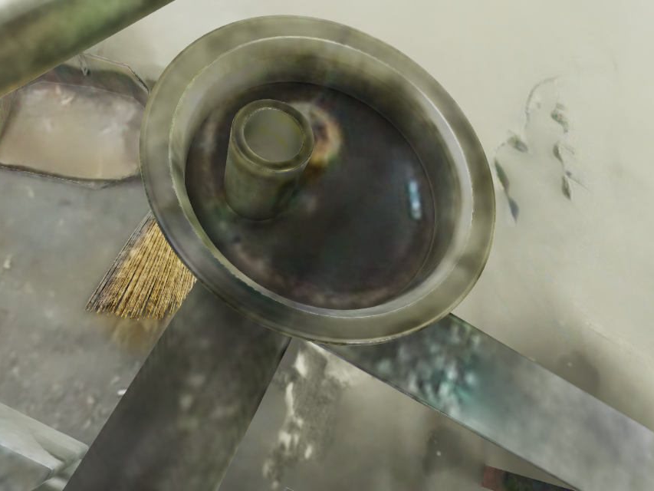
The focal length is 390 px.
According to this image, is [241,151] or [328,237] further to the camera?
[328,237]

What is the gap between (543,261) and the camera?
1171 millimetres

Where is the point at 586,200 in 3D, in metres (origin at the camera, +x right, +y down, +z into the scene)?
(0.840, -0.145, 1.312)

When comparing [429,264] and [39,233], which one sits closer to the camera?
[429,264]

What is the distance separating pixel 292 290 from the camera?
0.150m

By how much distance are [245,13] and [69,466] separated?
1.211 metres

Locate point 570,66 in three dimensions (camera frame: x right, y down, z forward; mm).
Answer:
(913, -674, 1522)

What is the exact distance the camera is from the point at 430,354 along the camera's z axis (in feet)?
0.668

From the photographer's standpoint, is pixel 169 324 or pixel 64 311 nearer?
pixel 169 324

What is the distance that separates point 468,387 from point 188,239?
0.161 meters

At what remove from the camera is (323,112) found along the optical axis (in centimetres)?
18.2

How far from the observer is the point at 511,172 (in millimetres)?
1248

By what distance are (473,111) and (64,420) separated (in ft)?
4.388

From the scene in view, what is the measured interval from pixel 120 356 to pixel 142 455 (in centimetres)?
70.3

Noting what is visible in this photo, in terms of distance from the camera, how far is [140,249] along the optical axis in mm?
809

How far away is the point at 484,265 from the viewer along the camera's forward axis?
5.95 inches

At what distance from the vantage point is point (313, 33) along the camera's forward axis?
0.165 metres
